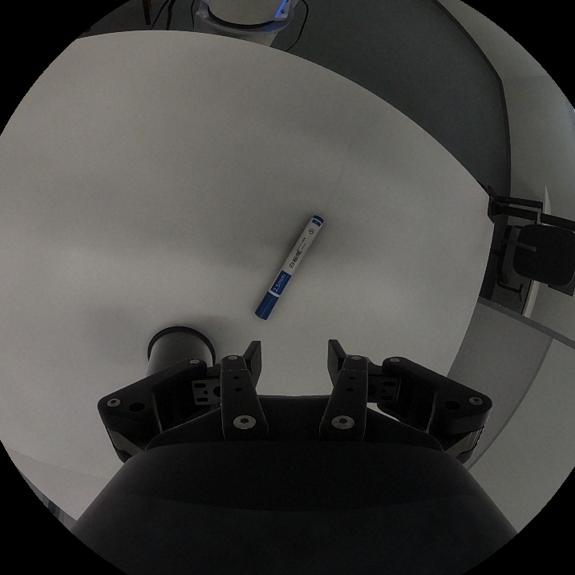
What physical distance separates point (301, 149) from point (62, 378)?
1.517 feet

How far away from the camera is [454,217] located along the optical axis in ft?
1.26

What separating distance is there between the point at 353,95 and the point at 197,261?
31.5cm

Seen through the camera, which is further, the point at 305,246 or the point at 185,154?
the point at 305,246

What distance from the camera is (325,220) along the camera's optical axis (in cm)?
28.3

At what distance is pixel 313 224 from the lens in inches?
10.37

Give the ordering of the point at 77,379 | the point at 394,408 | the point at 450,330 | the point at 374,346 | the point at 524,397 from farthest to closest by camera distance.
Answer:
1. the point at 524,397
2. the point at 450,330
3. the point at 374,346
4. the point at 77,379
5. the point at 394,408

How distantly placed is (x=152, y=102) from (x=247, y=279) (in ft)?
0.81

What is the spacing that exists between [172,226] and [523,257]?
2064 millimetres

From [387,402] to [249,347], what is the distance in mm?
83

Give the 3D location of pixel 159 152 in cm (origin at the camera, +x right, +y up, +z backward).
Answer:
(-13.8, 14.4, -18.9)

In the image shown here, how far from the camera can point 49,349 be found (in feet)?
0.61

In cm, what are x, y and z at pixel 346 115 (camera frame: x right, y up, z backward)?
(7.8, 23.6, -24.5)

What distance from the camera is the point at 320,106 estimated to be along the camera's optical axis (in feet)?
0.76

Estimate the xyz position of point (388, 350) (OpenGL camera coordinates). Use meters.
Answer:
(0.201, -0.125, -0.413)

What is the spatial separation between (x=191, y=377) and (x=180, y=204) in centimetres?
19.3

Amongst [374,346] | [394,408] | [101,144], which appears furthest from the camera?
[374,346]

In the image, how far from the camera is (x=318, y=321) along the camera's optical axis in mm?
326

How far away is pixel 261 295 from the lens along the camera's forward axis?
0.28 metres

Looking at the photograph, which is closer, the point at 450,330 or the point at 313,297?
the point at 313,297

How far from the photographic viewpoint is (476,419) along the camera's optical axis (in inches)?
1.81

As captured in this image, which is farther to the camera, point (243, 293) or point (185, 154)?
point (243, 293)

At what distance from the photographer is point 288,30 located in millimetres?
678
